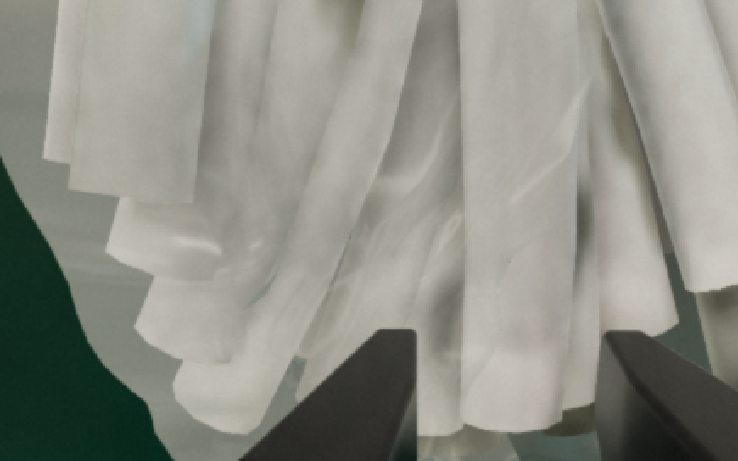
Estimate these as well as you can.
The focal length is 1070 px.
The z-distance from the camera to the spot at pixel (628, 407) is 0.094 metres.
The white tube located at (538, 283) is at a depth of 0.115 metres.
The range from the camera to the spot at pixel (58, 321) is 0.185 metres.
